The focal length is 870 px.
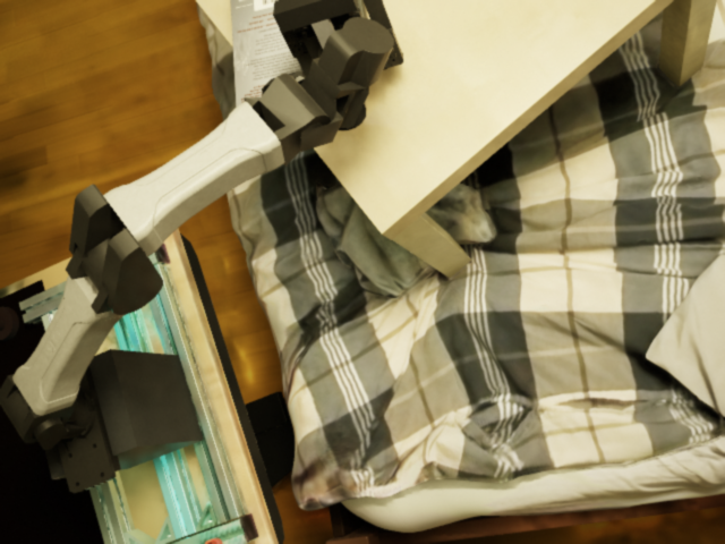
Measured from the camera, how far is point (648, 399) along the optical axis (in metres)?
1.38

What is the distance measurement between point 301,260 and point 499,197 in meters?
0.37

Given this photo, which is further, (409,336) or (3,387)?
(409,336)

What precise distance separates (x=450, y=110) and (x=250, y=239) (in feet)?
2.17

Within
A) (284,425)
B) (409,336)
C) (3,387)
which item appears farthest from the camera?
(284,425)

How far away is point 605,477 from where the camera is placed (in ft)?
4.62

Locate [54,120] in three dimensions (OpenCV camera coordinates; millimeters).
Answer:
(-914, -450, 2586)

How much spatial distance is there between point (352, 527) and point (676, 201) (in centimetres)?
90.1

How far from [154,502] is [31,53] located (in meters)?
1.74

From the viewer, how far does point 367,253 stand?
145.6cm

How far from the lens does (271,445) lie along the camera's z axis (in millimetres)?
2151

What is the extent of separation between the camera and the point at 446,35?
3.670 ft

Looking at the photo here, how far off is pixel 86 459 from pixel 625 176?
92.9 cm

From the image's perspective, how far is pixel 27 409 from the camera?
1.05 meters

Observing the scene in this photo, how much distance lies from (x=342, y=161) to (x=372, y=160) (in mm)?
40

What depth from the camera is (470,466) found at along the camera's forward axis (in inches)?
56.38

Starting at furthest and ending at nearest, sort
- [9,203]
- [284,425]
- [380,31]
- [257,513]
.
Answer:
[9,203] → [284,425] → [257,513] → [380,31]

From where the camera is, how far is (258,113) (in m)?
0.94

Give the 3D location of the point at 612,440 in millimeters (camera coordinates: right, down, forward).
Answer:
(396, 267, 1380)

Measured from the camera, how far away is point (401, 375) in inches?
58.89

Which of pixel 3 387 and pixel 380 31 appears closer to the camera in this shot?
pixel 380 31

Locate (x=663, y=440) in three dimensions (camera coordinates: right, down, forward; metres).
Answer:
(0.472, 0.264, 1.365)
